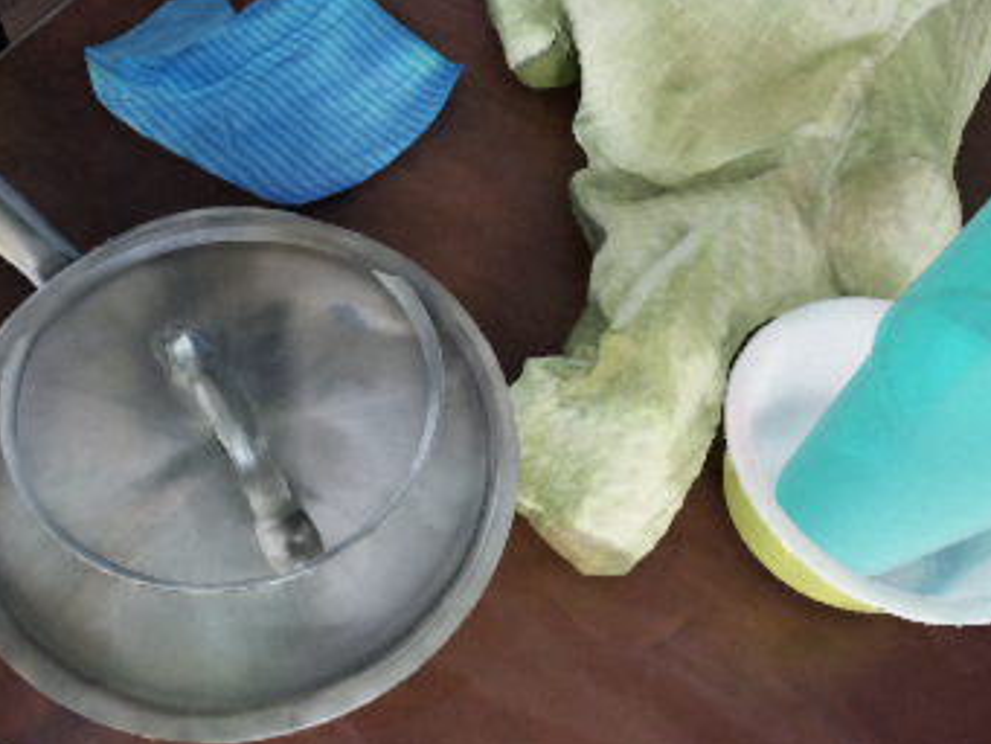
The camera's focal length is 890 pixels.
Q: how wide is the silver lid located at column 216, row 364, more than 40 centimeters? Yes or no?
A: no
Q: Depth to the silver pot located at column 27, row 248, please. Measure in cm. Digits only.
A: 33.6
Q: Which is the more distant of the silver lid located at column 216, row 364 and the blue towel located at column 312, row 129?
A: blue towel
